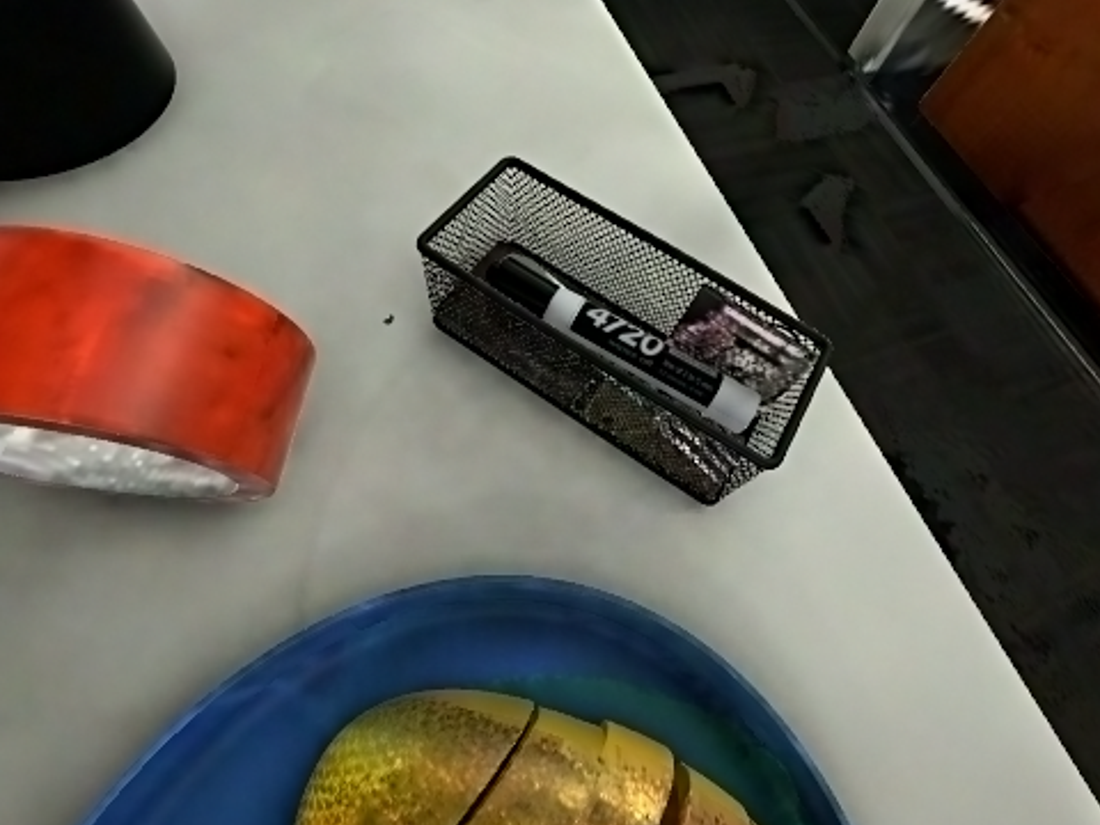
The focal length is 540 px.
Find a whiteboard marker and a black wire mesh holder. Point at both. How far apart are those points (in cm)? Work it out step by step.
Whiteboard marker: pixel (727, 395), depth ≈ 21.2 cm
Black wire mesh holder: pixel (750, 301), depth ≈ 20.2 cm
Offset across the image ≈ 3.7 cm
Depth offset = 21.2 − 20.2 = 1.0 cm
Distance = √(offset across the image² + depth offset²) = √(3.7² + 1.0²) = 3.8 cm
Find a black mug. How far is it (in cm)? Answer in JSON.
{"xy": [63, 67], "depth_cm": 23.0}
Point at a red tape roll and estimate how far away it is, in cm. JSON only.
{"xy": [17, 367], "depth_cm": 12.0}
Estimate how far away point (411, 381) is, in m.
0.23
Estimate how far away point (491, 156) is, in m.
0.30
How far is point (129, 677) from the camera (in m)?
0.18
